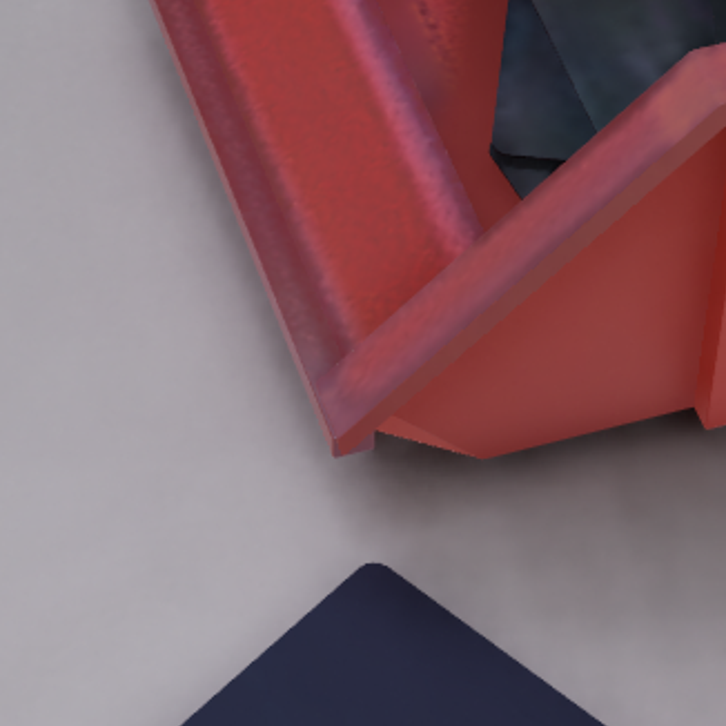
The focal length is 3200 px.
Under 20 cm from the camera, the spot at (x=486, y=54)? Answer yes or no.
no
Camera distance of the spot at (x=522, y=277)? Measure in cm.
43.4 cm
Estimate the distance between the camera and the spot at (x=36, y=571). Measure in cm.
46.5 cm
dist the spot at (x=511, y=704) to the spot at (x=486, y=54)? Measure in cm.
12.9 cm
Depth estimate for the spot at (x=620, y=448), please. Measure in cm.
48.1 cm
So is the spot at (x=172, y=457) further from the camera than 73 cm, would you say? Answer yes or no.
no
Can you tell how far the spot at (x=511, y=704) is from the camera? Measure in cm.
44.8 cm
